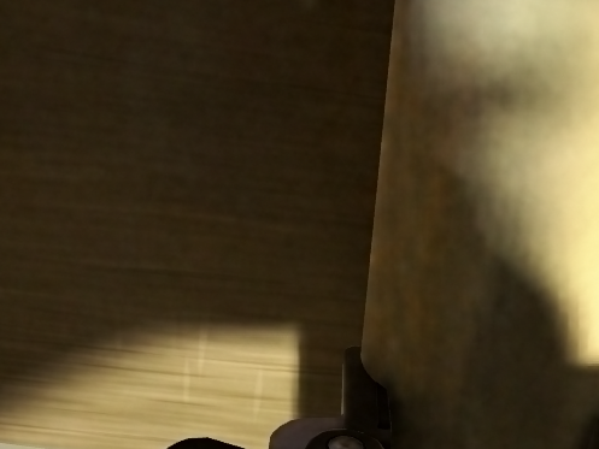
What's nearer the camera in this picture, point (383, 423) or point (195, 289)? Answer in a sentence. Point (383, 423) is closer to the camera.
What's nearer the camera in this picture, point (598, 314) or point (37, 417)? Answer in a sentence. Point (598, 314) is closer to the camera.
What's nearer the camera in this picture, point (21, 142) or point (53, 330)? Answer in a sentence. Point (21, 142) is closer to the camera.
